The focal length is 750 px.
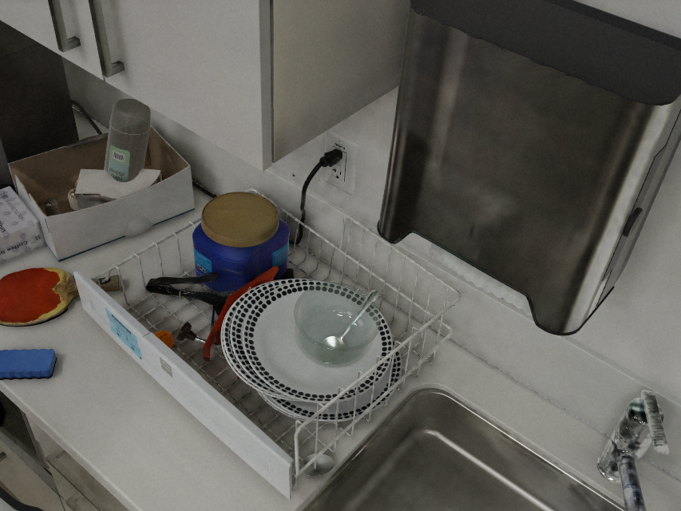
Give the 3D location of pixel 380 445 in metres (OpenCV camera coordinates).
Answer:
(0.071, 0.339, 1.339)

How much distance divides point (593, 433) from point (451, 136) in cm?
66.6

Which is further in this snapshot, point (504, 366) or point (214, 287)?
point (214, 287)

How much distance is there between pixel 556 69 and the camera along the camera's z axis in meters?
0.817

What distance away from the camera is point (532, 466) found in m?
1.325

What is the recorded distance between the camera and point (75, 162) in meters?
1.684

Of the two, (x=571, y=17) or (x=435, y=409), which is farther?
(x=435, y=409)

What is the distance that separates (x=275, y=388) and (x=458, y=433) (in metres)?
0.397

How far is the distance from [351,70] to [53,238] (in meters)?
0.758

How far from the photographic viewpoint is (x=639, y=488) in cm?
110.4

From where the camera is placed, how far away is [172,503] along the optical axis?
118.3 centimetres

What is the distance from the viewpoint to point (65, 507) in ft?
5.449

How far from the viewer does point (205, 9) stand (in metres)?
0.948

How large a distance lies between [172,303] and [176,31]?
63.5 centimetres

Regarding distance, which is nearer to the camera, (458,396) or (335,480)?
(335,480)

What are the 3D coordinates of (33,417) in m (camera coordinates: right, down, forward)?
(-0.532, 0.281, 1.310)

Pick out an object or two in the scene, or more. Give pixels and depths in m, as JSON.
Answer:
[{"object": "red table tennis paddle", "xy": [17, 306], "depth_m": 1.450}, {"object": "white dish rack", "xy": [143, 346], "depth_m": 1.268}, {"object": "open cardboard box", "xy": [157, 194], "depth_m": 1.595}, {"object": "white printed box", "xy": [7, 238], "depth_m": 1.522}]

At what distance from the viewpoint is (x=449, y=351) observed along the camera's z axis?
1443mm
